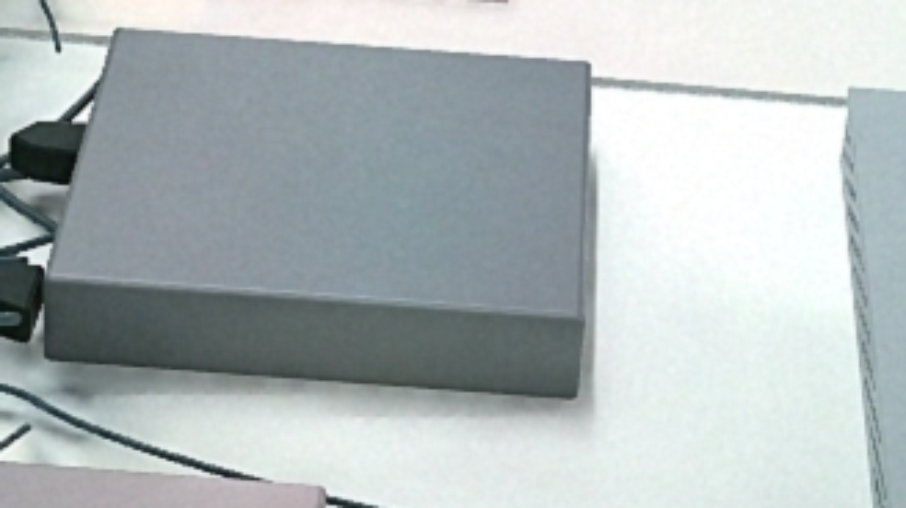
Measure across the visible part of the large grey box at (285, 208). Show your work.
True span ≈ 21.9 cm
Edges: (66, 192), (587, 231)
Apparent span = sqrt((587 - 66)^2 + (231 - 192)^2) = 522 px
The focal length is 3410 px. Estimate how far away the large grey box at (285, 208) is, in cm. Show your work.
Depth = focal length * true span / apparent span = 3410 * 21.9 / 522 = 143.1 cm
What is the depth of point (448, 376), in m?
1.39
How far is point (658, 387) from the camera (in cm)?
140.6
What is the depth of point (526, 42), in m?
1.66
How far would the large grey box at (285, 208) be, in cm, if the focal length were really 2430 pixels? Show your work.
Depth = focal length * true span / apparent span = 2430 * 21.9 / 522 = 101.9 cm
